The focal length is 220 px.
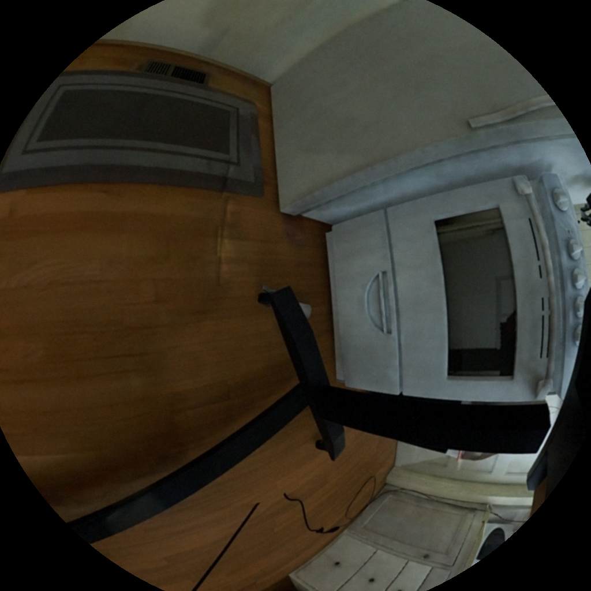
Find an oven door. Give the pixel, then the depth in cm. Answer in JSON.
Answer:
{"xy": [497, 241], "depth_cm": 39.4}

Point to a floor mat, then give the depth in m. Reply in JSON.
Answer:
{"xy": [171, 134], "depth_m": 0.471}

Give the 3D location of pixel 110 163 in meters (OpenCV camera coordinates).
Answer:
(-0.478, -0.341, 0.361)

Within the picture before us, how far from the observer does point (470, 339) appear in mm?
459

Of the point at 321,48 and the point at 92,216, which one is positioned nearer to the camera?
the point at 92,216

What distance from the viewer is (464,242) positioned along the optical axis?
18.29 inches

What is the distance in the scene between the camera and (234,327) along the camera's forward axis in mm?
596

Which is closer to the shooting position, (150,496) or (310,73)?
(150,496)

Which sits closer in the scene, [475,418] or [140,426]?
[475,418]

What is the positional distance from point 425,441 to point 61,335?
0.817 m

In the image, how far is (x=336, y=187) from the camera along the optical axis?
1.863 ft

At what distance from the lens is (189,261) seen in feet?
1.724

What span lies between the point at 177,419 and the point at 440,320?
0.743m

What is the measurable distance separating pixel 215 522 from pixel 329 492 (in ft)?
1.983

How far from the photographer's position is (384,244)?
2.106ft

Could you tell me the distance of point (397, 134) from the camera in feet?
1.296

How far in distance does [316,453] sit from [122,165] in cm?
118.9

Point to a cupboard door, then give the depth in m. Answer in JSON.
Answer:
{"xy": [403, 520], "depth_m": 0.807}

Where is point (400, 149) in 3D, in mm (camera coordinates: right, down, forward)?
(243, -340, 399)

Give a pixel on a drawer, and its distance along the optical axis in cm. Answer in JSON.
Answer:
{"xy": [343, 543], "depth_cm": 73.4}

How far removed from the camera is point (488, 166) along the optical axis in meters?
0.364
